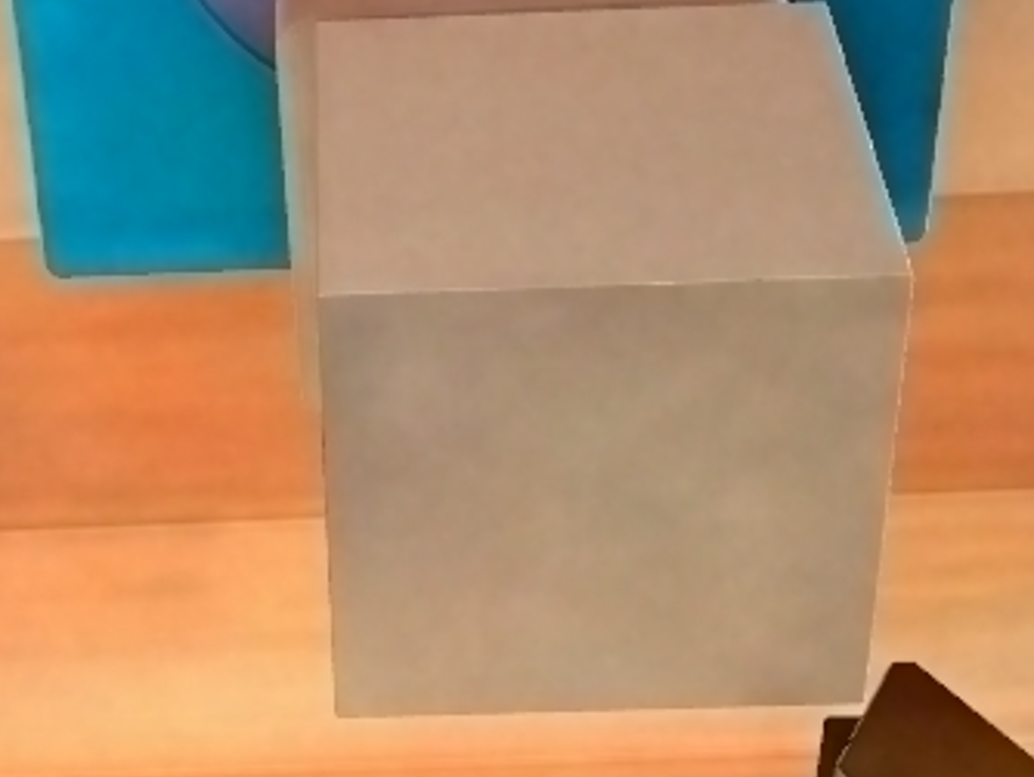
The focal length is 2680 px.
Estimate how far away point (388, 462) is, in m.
0.139
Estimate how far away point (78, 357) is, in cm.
22.5
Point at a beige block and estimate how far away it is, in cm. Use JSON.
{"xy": [558, 422], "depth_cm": 13.8}
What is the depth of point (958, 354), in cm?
22.3
